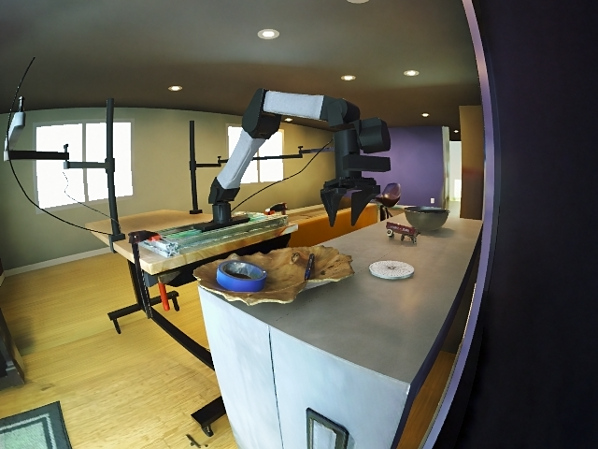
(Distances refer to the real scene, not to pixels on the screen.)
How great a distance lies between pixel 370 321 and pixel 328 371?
104 millimetres

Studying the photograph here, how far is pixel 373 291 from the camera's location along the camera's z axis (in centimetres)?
48.2

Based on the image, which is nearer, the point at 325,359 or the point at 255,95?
the point at 325,359

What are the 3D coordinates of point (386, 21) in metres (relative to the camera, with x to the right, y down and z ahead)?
(0.682, -1.587, 1.608)

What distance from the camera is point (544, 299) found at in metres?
0.272

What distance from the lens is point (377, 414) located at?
0.898 feet

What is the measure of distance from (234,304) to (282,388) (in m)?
0.169

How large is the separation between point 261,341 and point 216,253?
41.3 centimetres

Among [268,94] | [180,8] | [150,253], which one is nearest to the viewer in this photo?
[268,94]

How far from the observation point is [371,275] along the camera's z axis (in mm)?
561

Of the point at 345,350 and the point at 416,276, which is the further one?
the point at 416,276

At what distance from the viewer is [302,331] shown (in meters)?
0.363

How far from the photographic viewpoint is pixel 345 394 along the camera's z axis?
30.5 cm

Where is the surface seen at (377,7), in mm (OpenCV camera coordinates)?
(556, -1547, 1425)

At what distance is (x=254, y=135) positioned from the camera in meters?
0.684

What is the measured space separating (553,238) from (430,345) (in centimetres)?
24.8

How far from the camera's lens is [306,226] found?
256.9 centimetres
